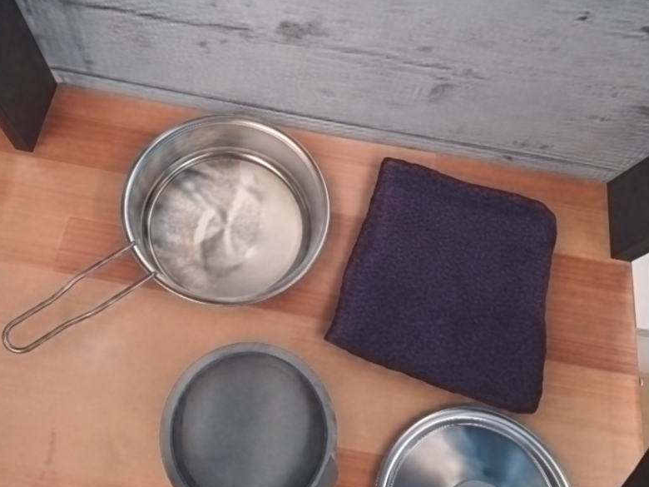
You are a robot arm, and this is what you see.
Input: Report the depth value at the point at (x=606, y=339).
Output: 27.8 centimetres.
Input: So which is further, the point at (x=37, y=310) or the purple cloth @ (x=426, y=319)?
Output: The purple cloth @ (x=426, y=319).
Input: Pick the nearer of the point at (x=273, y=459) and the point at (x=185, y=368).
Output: The point at (x=273, y=459).
